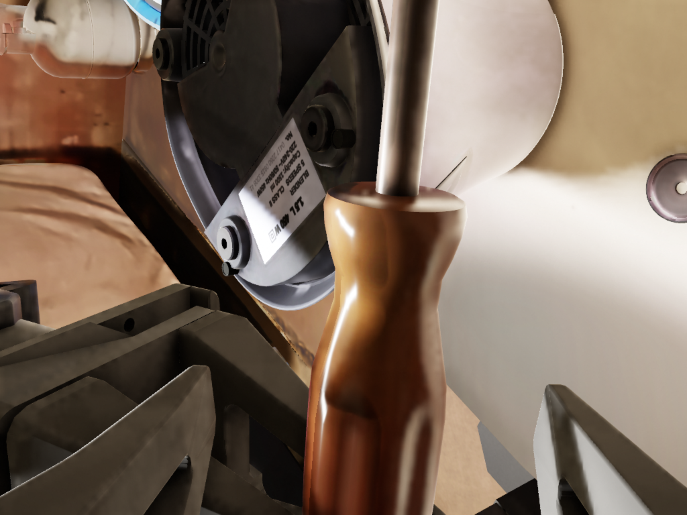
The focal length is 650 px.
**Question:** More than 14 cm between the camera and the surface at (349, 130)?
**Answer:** yes

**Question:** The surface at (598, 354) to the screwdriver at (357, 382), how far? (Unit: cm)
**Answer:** 25.7 cm

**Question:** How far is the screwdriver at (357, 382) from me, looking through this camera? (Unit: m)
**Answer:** 0.111 m

